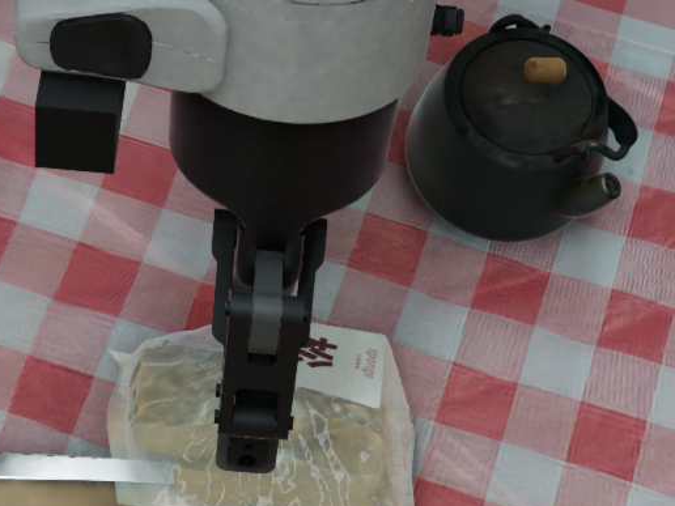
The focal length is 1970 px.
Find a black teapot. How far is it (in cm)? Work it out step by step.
Pixel: (437, 127)
Edges: (427, 206), (600, 77)
Span in the image = √((600 - 427)² + (206 - 77)²) = 216 px
Actual span ≈ 9.8 cm
Distance = focal length × actual span / span in the image = 1970 × 9.8 / 216 = 89.4 cm
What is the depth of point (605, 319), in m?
0.92
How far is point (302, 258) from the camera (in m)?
0.68
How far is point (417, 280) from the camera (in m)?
0.92
